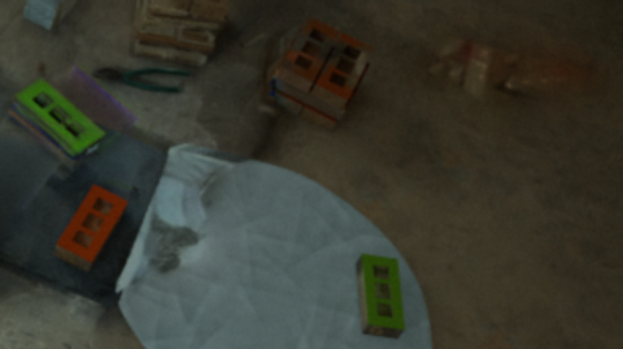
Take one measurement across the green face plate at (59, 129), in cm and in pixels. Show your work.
Physical size ~ 19.7 cm
Opposite edges: (26, 86), (92, 144)
Size in pixels = sqrt((92 - 26)**2 + (144 - 86)**2) = 88 px
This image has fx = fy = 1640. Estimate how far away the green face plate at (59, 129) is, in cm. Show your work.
Depth = focal length * physical size / size in pixels = 1640 * 19.7 / 88 = 367.1 cm
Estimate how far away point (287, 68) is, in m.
3.649
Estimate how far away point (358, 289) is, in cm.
349.7
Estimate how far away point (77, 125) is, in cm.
347.8
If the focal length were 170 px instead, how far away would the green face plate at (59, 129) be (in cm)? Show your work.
Depth = focal length * physical size / size in pixels = 170 * 19.7 / 88 = 38.1 cm
